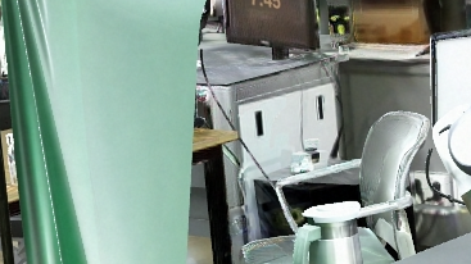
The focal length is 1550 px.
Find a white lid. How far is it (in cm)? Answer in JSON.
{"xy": [327, 217], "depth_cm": 240.9}
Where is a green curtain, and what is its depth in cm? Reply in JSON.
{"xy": [89, 81], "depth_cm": 195.4}
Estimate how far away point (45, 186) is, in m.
2.47
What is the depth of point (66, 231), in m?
2.35
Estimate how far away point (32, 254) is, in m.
2.59
